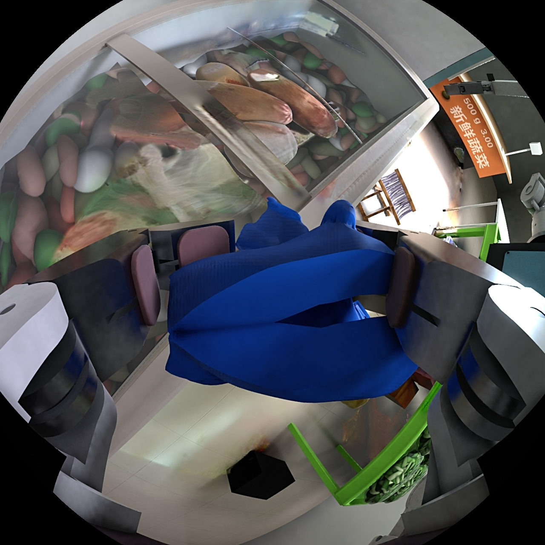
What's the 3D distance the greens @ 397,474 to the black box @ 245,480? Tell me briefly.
Roughly 104.1 centimetres.
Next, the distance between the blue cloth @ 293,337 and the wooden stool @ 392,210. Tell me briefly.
approx 133.5 centimetres
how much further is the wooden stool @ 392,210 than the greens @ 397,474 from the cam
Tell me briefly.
Around 55.6 centimetres, I think.
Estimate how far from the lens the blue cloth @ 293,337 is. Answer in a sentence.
It's roughly 7.5 centimetres from the lens.
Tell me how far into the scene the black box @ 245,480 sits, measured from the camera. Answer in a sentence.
Its depth is about 100.4 centimetres.
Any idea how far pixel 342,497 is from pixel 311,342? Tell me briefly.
About 129.6 centimetres, straight-line.
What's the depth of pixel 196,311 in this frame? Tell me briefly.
Close to 7.5 centimetres.
